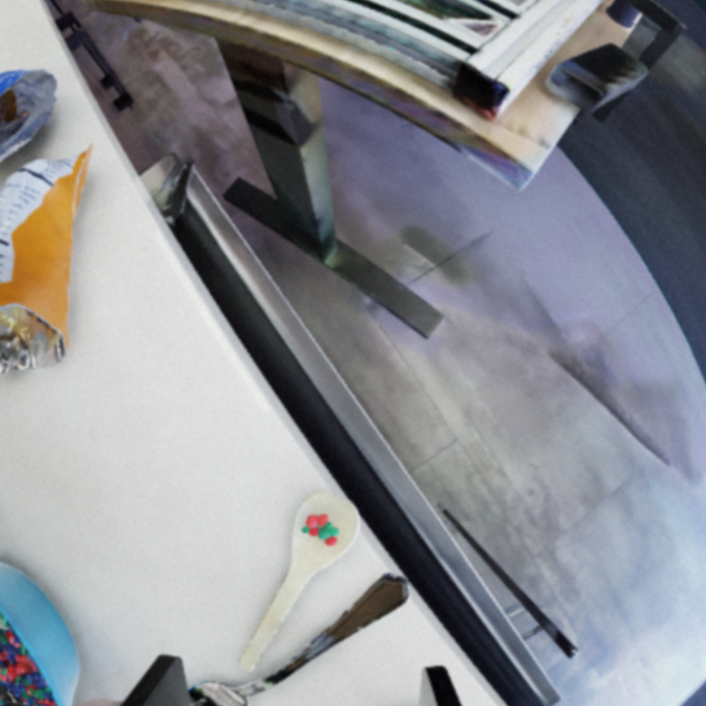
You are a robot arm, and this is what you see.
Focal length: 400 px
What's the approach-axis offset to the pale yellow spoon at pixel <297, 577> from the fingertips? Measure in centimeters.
around 10.5 centimeters
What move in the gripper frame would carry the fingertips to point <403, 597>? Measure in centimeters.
right: 5.0 centimeters, down: 2.3 centimeters, forward: 10.8 centimeters
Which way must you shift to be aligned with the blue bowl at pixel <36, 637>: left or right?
left
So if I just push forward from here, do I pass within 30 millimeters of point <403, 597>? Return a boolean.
false
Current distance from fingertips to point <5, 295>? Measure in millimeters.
around 229 millimeters
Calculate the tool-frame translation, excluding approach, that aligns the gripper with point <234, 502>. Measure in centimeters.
left: 4.9 centimeters, up: 3.4 centimeters
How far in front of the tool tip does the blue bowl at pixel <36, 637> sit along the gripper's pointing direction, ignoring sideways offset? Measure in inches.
around 2.5 inches
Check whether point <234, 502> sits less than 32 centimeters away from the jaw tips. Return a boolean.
true
